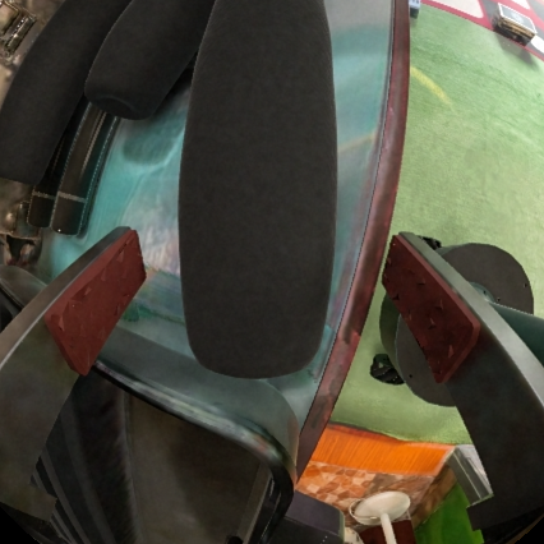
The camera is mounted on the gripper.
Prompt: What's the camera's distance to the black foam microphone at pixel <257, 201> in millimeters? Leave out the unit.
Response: 58

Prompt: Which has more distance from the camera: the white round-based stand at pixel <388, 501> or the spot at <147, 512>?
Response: white round-based stand at pixel <388, 501>

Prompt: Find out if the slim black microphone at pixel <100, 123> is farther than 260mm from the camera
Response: no

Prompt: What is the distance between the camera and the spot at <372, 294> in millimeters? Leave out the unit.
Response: 104

